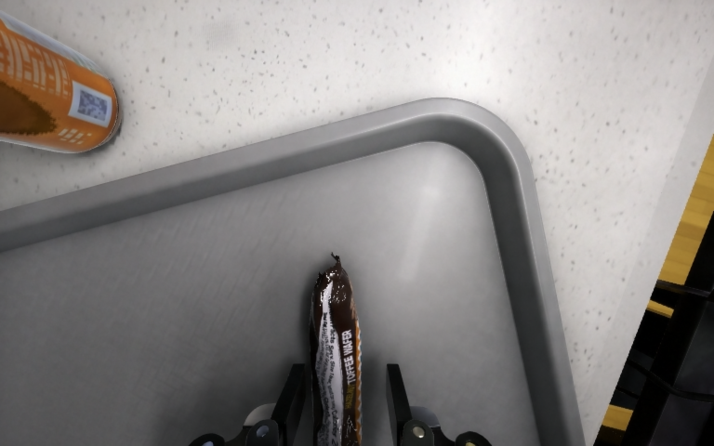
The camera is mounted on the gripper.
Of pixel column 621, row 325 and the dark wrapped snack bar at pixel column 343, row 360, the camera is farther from pixel column 621, row 325.
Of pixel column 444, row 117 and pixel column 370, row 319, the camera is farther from pixel column 370, row 319.
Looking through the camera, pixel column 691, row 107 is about 149 millimetres away.
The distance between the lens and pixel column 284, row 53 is 143 millimetres.
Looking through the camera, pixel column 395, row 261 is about 152 millimetres away.
